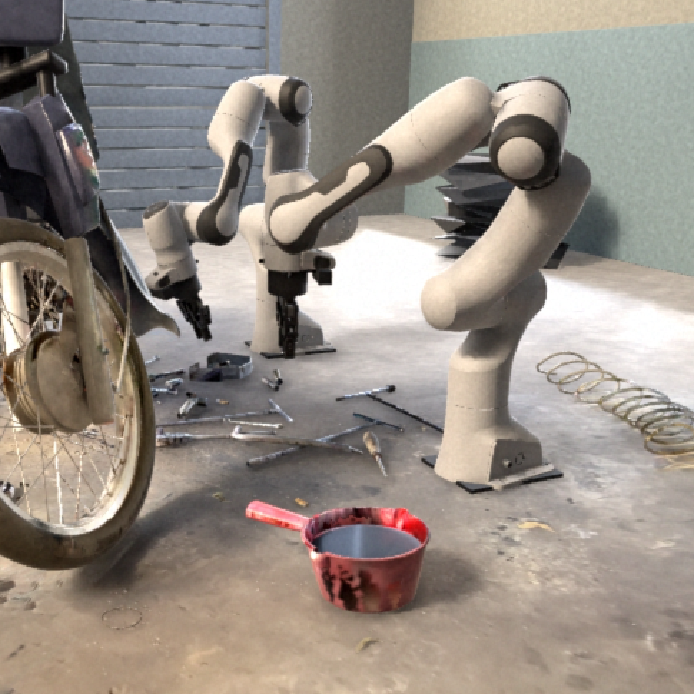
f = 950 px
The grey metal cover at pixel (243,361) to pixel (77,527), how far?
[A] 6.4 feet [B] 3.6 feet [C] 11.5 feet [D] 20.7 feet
[B]
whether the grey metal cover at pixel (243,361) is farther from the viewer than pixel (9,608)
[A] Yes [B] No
[A]
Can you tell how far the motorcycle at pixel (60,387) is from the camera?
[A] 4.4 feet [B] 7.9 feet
[A]
